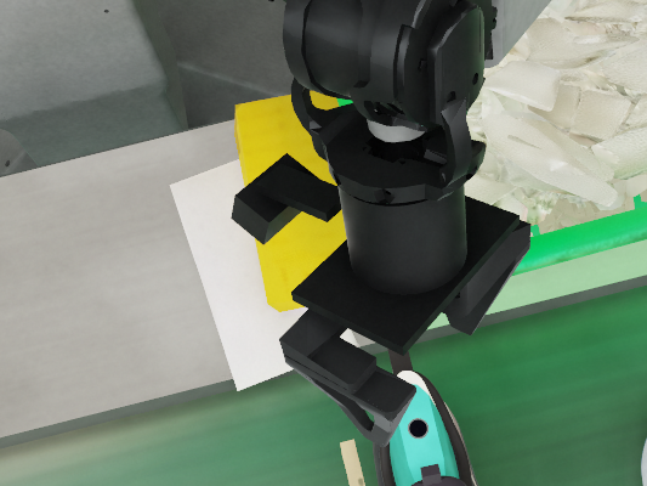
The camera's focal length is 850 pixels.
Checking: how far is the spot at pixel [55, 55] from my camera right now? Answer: 0.787 m from the camera.
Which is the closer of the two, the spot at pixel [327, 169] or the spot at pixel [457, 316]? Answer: The spot at pixel [457, 316] is in front.
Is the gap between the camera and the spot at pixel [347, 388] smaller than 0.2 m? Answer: No.
